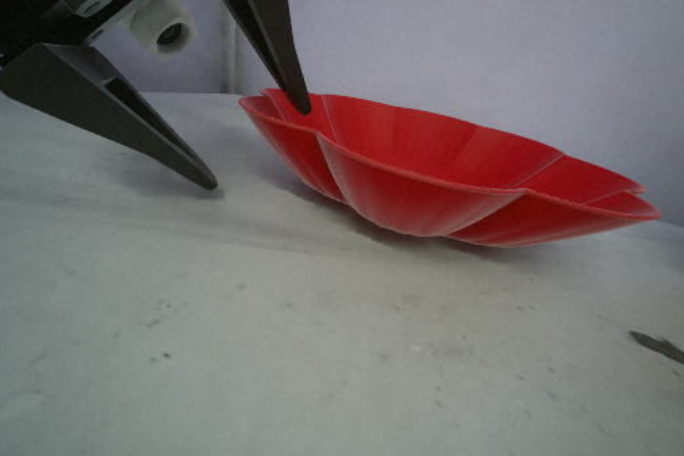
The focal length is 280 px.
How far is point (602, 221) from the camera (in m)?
0.103
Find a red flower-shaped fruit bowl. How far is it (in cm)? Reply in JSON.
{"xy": [488, 191], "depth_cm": 9.2}
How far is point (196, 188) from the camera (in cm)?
16.7
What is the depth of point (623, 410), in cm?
9.2
